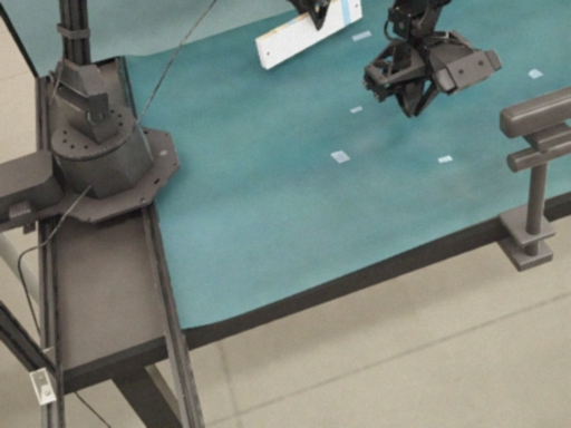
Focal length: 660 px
what is distance between the wooden board at column 337, row 16 and pixel column 183, row 278
1) 589 millimeters
2) 340 millimeters
=> 1
Which is the more distant of pixel column 104, row 282 and pixel column 507, row 135?
1) pixel column 507, row 135
2) pixel column 104, row 282
=> 2
how far between pixel column 104, row 282 and pixel column 160, row 329
1) 73 millimeters
2) 228 millimeters
3) 129 millimeters
=> 3
What is the range offset of pixel column 515, row 44 behind pixel column 183, row 278?
1) 1034 millimeters
2) 491 millimeters
3) 2178 millimeters
4) 233 millimeters
=> 4
Would you say pixel column 160, row 329 or pixel column 52, row 52 is farther from the camera?
1) pixel column 52, row 52
2) pixel column 160, row 329
=> 1
Which is the more faraway one, the wooden board at column 337, row 16 or pixel column 542, row 99?
1) the wooden board at column 337, row 16
2) pixel column 542, row 99
=> 1
